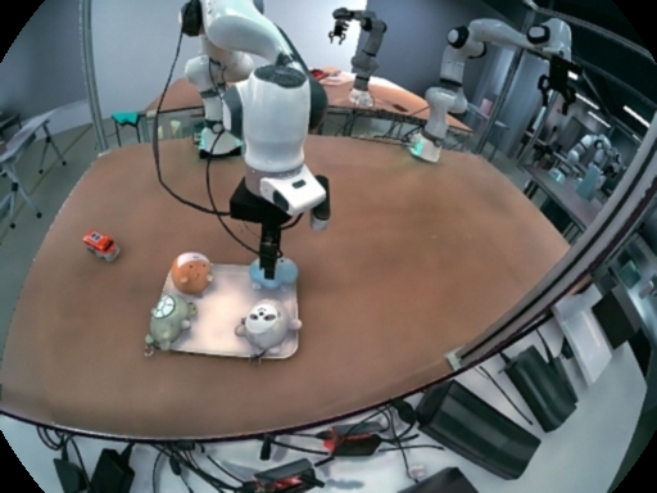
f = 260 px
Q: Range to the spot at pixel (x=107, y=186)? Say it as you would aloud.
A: Seventy-two centimetres.
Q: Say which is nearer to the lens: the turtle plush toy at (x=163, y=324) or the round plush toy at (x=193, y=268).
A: The turtle plush toy.
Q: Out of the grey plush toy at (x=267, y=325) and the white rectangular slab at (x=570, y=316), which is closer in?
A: The grey plush toy.
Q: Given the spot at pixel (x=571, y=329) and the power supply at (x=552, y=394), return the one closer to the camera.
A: The power supply at (x=552, y=394).
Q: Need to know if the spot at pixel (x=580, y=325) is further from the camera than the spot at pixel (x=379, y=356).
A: Yes.
